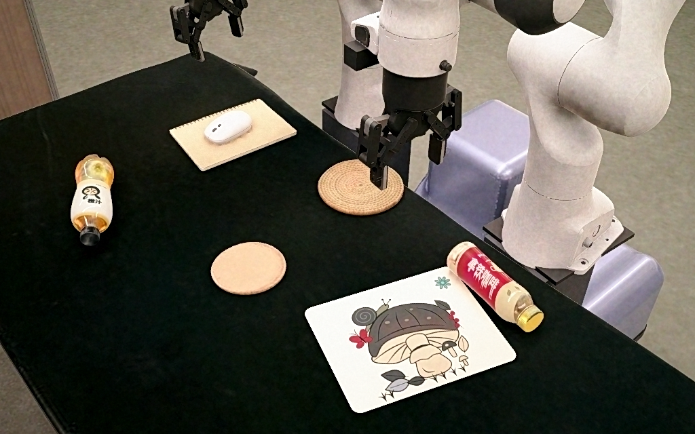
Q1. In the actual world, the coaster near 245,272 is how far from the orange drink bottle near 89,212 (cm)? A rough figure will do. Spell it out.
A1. twenty-nine centimetres

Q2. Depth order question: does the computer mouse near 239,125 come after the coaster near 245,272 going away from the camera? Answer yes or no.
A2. yes

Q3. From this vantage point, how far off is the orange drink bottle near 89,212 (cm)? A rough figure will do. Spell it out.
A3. one hundred twenty-five centimetres

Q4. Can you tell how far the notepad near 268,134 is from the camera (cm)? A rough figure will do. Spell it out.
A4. one hundred fifty-one centimetres

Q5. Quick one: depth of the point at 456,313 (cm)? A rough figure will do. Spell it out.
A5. one hundred sixteen centimetres

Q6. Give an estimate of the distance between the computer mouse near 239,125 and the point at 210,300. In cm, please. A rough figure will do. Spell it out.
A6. forty-five centimetres

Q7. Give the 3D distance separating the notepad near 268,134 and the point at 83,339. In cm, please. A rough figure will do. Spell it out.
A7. fifty-eight centimetres

